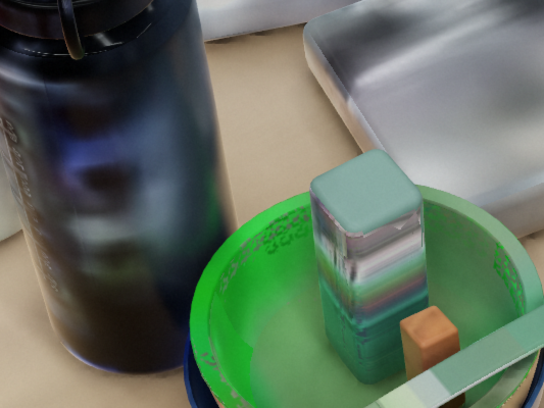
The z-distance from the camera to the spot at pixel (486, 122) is 107.6 cm.
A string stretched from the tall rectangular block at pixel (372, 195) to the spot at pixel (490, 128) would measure 14.0 cm.
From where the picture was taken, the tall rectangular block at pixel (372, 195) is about 94.9 cm away.
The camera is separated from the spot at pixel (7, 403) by 104.2 cm.
